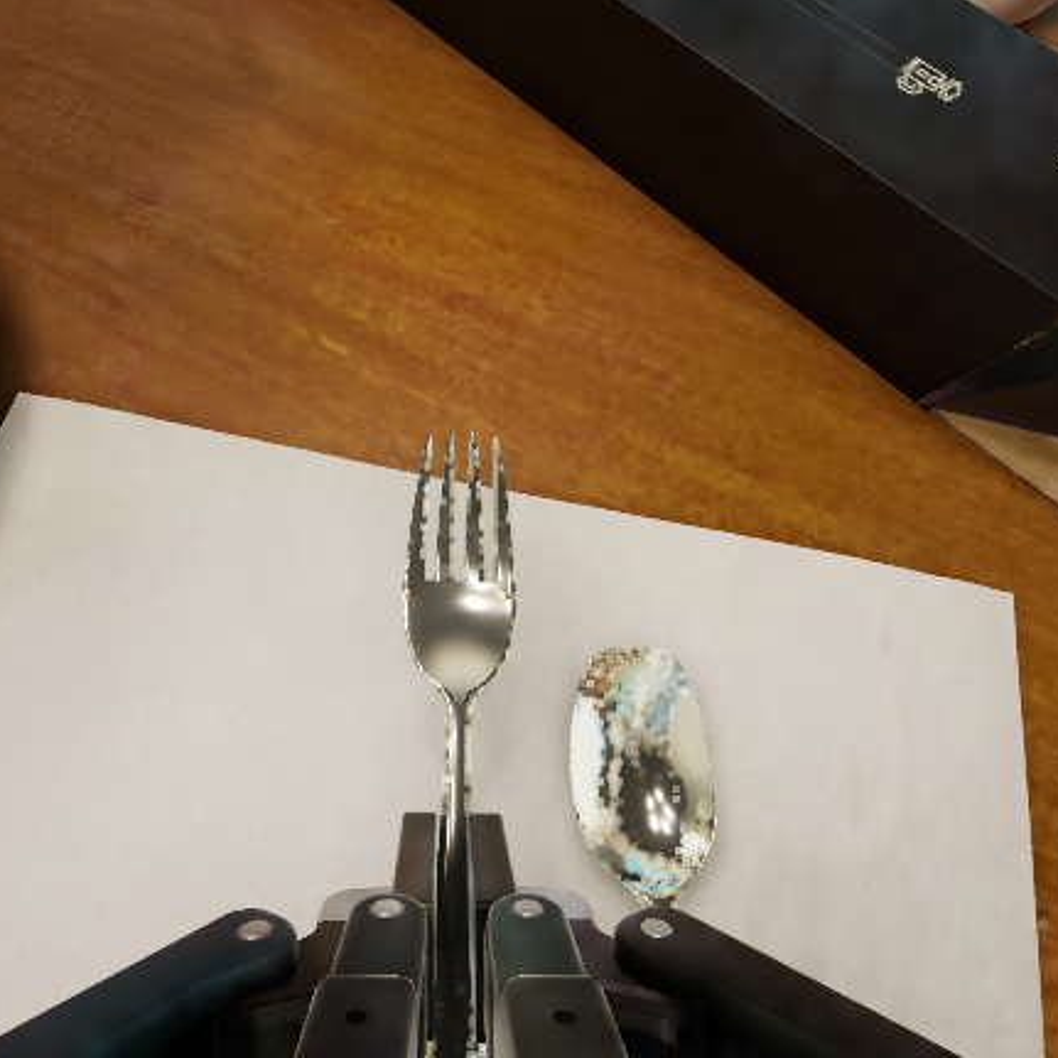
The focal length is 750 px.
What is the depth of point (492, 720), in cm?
23.3
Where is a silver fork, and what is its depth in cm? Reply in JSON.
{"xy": [472, 634], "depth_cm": 17.6}
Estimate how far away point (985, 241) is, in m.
0.214
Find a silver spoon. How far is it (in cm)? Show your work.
Location: (649, 816)
Opposite edges: (572, 781), (711, 771)
Apparent span = √((711 - 572)² + (781 - 771)²) = 139 px
Actual span ≈ 4.0 cm
Depth = focal length × actual span / apparent span = 750 × 4.0 / 139 = 21.6 cm
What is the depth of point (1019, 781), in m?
0.224
